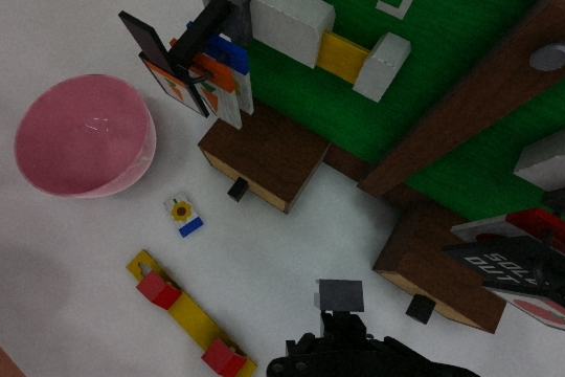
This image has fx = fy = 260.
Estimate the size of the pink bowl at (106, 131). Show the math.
Actual size ≈ 15.5 cm
Edges: (14, 136), (155, 136)
Apparent size = 155 − 14 = 141 px
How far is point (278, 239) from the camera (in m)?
0.33
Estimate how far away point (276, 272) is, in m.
0.31
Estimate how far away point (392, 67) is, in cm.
14.2
